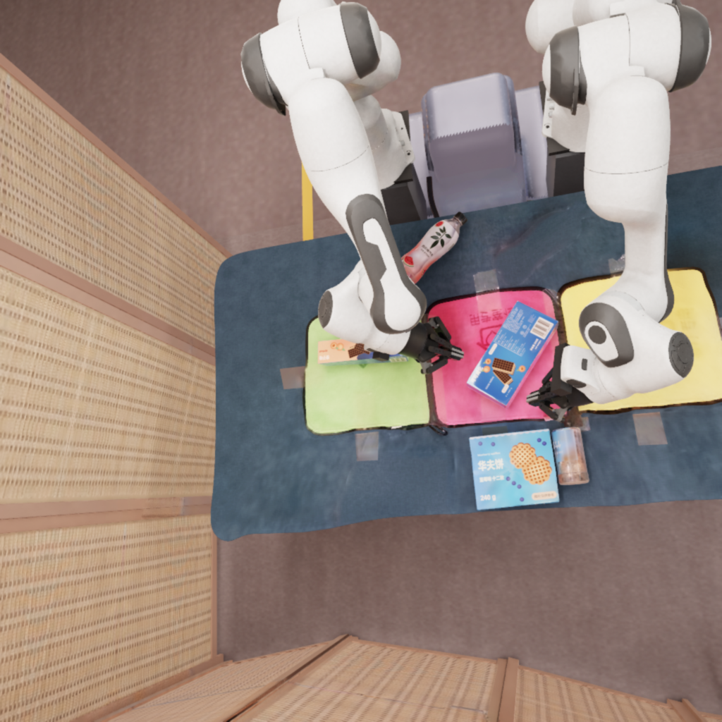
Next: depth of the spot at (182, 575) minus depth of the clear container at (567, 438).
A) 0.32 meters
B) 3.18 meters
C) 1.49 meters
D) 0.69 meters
D
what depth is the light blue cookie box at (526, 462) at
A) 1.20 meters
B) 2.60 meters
A
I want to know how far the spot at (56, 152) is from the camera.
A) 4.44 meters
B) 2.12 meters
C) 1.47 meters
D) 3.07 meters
C
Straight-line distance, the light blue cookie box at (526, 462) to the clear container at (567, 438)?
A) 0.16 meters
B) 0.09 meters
B
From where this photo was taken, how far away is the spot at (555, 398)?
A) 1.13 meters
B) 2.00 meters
A
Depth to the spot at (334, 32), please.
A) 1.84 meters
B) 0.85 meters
B
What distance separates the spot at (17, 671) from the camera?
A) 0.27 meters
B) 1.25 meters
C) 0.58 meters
B
